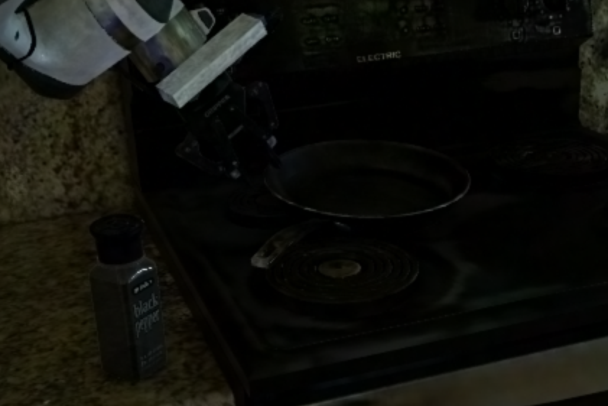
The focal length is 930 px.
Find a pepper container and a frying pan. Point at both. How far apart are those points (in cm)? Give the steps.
Pepper container: at (129, 272), depth ≈ 94.8 cm
Frying pan: at (312, 174), depth ≈ 135.0 cm
Gap across the image ≈ 23.8 cm
Depth gap = 135.0 - 94.8 = 40.2 cm
Distance = sqrt(gap across the image^2 + depth gap^2) = sqrt(23.8^2 + 40.2^2) = 46.7 cm
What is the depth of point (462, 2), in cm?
145.0
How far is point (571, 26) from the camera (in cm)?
150.8
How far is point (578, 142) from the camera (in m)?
1.468
